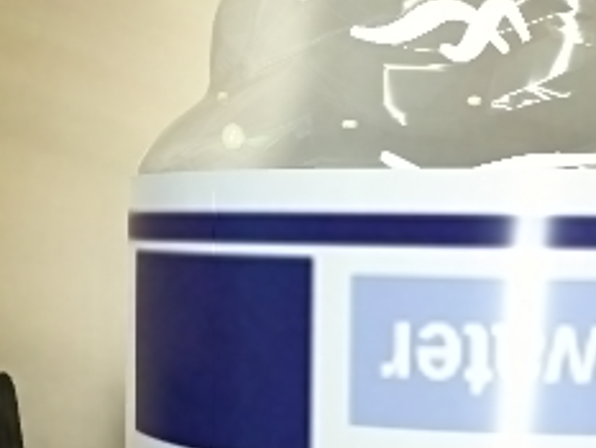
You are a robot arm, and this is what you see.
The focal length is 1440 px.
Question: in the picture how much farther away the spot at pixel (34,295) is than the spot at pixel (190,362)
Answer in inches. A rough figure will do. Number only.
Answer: 2

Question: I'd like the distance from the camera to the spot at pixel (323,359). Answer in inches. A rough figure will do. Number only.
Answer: 4

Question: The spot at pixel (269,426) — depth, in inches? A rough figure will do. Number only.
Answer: 4

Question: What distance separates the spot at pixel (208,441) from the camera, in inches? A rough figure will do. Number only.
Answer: 4

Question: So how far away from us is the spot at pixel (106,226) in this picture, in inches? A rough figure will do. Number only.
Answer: 6

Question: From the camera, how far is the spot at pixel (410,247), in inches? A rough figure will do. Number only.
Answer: 3

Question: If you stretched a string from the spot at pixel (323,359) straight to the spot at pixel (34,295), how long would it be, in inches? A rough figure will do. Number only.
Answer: 3

